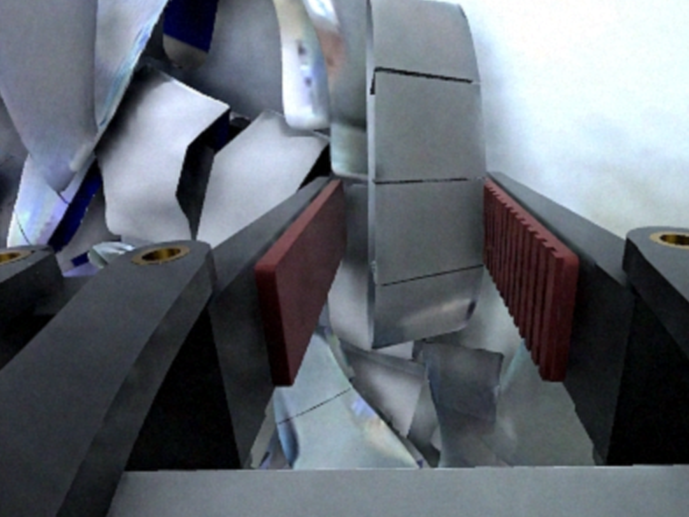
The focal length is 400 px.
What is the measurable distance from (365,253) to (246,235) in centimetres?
6.2

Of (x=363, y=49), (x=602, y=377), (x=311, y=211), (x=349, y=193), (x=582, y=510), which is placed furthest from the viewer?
(x=349, y=193)

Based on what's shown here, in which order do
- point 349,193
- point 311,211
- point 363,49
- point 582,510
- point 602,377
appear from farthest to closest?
point 349,193 > point 363,49 > point 311,211 > point 602,377 > point 582,510

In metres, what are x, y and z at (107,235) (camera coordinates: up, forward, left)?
(0.009, 0.156, 0.082)

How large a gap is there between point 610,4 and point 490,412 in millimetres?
121

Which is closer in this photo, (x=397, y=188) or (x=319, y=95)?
(x=397, y=188)

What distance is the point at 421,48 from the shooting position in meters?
0.090

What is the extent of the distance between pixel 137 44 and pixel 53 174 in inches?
1.69

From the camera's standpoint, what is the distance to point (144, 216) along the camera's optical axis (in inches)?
5.23

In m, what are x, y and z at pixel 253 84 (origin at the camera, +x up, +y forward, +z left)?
(0.060, 0.142, 0.030)

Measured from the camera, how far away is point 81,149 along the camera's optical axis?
117 mm

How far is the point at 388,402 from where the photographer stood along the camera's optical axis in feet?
0.445

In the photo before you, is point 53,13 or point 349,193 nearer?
point 53,13

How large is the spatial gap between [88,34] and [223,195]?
48 millimetres

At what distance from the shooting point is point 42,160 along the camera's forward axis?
0.393ft

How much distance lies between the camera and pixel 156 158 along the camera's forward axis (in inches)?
4.66

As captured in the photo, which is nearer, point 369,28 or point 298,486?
point 298,486

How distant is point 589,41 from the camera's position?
10.1 centimetres

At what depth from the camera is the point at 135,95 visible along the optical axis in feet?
0.410

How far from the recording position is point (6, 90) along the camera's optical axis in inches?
4.33

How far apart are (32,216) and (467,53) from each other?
0.480 ft

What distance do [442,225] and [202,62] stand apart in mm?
101

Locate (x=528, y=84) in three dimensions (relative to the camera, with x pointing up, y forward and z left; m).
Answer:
(0.051, 0.110, -0.054)
